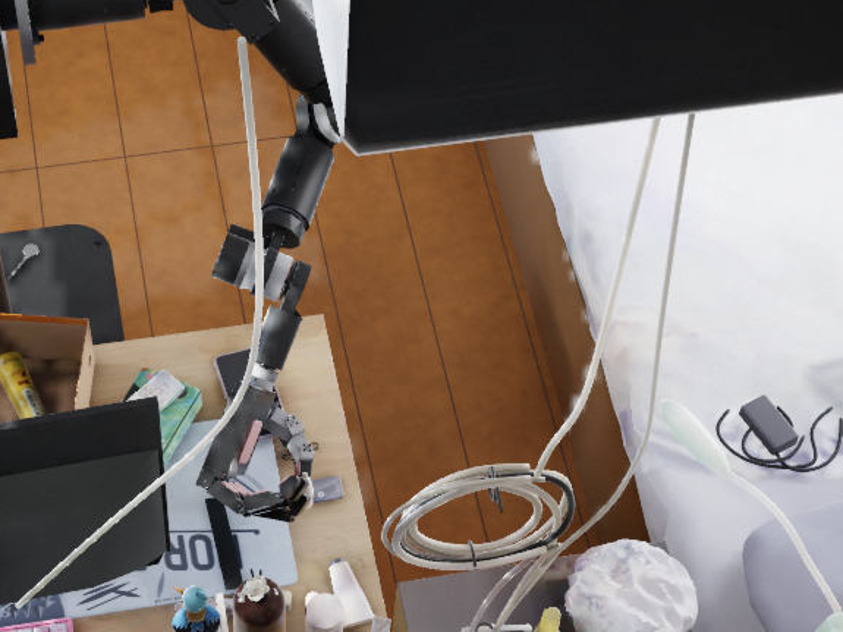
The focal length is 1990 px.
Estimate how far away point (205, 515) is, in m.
2.968
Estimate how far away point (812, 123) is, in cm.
381.7
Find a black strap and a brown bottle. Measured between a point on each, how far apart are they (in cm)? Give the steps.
Black strap: at (214, 512), depth: about 296.8 cm
Brown bottle: at (267, 600), depth: about 274.5 cm
Offset across the image: about 13.2 cm
Depth offset = 296.8 - 274.5 = 22.3 cm
Distance = sqrt(offset across the image^2 + depth offset^2) = sqrt(13.2^2 + 22.3^2) = 25.9 cm
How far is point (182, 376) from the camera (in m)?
3.109
